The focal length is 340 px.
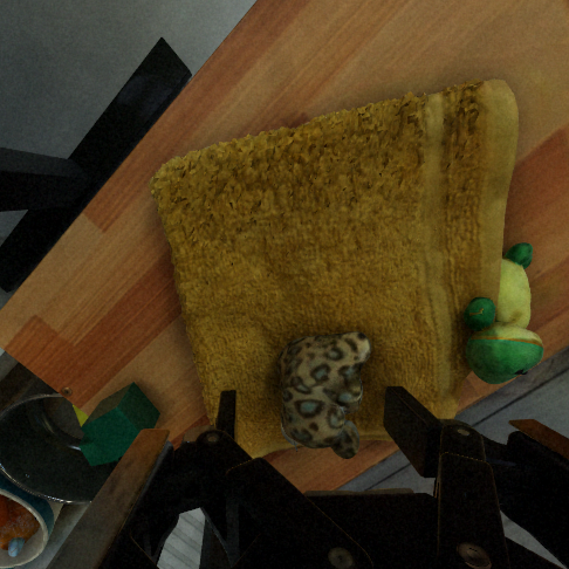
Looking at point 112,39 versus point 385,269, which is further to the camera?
point 112,39

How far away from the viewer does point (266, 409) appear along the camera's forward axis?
0.192 meters

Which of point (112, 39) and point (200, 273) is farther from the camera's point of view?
point (112, 39)

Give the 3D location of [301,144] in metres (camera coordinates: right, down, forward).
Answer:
(0.005, -0.063, 0.168)

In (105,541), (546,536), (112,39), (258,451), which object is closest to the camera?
(105,541)

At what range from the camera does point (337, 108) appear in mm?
179

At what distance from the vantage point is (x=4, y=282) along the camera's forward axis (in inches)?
27.13

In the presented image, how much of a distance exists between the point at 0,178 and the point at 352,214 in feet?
1.591

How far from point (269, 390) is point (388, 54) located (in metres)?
0.175

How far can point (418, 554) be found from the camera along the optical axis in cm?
6.9

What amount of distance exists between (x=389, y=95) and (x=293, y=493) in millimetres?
178

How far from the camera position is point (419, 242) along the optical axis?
0.593 feet

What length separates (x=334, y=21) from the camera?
171 millimetres

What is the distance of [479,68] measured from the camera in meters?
0.181

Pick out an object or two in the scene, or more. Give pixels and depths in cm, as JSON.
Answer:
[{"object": "leopard print plush", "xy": [320, 367], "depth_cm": 16.1}, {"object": "green cube", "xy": [117, 431], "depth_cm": 18.0}]

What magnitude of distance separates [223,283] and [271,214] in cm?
4.1

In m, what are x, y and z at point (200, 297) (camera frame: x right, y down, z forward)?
(-0.045, 0.009, 0.169)

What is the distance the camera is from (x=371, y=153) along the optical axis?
0.171 meters
